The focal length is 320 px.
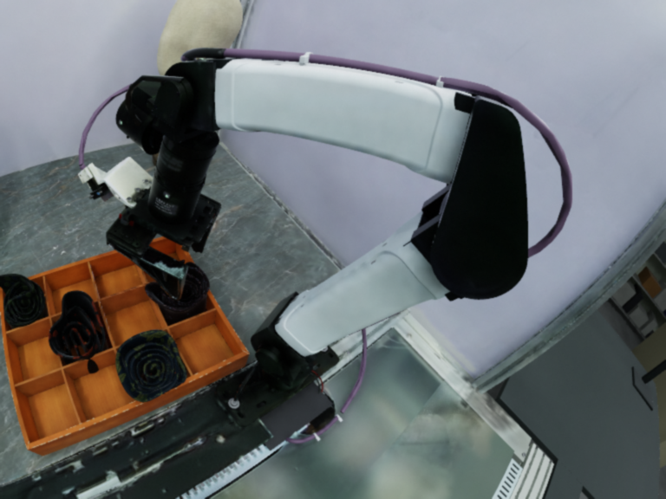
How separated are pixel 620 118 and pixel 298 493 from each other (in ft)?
2.303

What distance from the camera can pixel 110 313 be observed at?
1.349 feet

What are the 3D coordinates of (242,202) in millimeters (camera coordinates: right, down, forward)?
(-217, -113, 730)

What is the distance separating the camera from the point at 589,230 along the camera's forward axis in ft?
1.265

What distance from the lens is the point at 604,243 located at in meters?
0.371

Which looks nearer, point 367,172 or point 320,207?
point 367,172

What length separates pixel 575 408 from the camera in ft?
2.000

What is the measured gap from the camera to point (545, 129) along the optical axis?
0.515 feet

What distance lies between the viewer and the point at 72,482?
221 millimetres

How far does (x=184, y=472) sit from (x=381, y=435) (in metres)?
0.300

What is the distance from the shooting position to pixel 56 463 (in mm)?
233

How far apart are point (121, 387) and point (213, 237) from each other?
35.4cm

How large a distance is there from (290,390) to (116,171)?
37.2 cm

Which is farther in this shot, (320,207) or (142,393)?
(320,207)

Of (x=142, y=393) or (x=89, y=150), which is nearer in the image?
(x=142, y=393)

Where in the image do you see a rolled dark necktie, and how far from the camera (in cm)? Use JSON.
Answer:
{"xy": [80, 310], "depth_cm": 34.0}

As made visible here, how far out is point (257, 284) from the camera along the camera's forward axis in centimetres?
57.8

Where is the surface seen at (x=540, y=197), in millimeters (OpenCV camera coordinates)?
(336, -83, 431)
